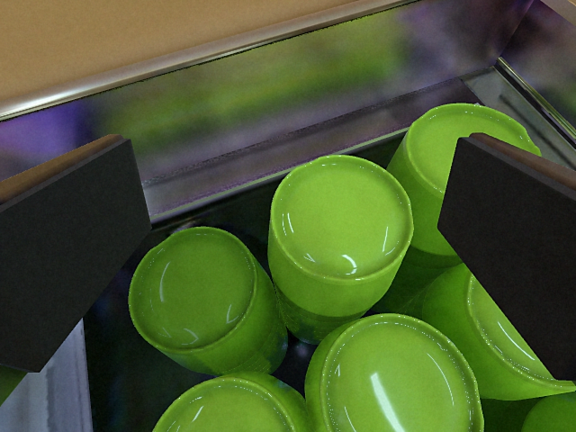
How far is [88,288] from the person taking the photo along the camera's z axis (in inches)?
2.73

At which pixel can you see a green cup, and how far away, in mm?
(335, 258), 199 mm

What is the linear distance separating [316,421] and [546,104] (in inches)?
12.38

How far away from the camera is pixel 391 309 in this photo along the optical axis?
46.5 centimetres

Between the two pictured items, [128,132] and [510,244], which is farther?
[128,132]

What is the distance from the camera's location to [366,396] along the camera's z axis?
18.9 centimetres

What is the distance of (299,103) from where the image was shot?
259 millimetres

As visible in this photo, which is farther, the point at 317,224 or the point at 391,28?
the point at 391,28

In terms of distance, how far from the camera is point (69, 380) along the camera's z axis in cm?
20.0

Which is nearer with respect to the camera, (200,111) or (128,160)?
(128,160)

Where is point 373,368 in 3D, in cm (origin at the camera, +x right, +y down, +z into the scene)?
(5.2, 9.3, 19.6)

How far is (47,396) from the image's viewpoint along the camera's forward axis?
197 millimetres

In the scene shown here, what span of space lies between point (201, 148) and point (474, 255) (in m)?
0.226

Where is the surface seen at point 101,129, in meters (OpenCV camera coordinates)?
(-0.123, -0.057, 0.212)

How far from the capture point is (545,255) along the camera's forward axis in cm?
5.6

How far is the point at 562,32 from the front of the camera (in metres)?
0.249

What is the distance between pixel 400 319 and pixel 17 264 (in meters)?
0.206

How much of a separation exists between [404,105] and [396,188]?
114mm
